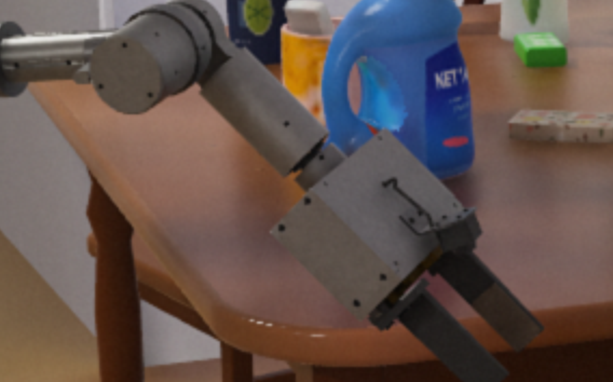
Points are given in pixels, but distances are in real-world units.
> How far is pixel (413, 147) located from pixel (96, 201)? No need to be exact. Don't use digits.
Seventy-six centimetres
> What's farther from the viewpoint: the small floral box at (534, 130) or pixel (503, 24)?
Pixel (503, 24)
> Camera-to-pixel (413, 147) range? No need to be exact. Don't use digits.
Two hundred thirty-five centimetres
> From the camera's point of view, is pixel (475, 301) more than 100 centimetres away? True or false?
True
> Am I right that pixel (387, 35) is closer to the camera than pixel (331, 158), or not? True or false?
False
> Distance between pixel (387, 35) and the small floral box at (534, 130) please
No need to be exact. Don't use digits.
Twenty-six centimetres
> Tell me how far into the scene pixel (96, 201) sits, measured from the camera. No need to be exact. Don't use digits.
Three hundred three centimetres
> Taking 120 centimetres as the threshold, is pixel (609, 141) beyond it from the camera? True or false?
True
